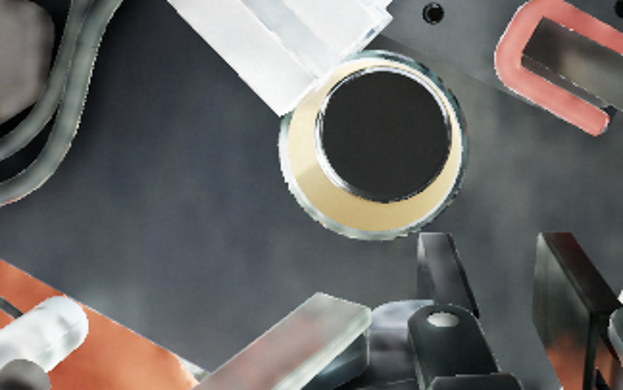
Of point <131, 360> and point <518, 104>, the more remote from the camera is point <131, 360>.
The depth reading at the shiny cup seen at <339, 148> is twenty-six centimetres.
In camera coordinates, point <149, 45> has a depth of twenty-seven centimetres.
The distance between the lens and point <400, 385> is twelve centimetres.
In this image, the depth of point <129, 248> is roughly twenty-nine centimetres.
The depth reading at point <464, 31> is twenty-four centimetres.
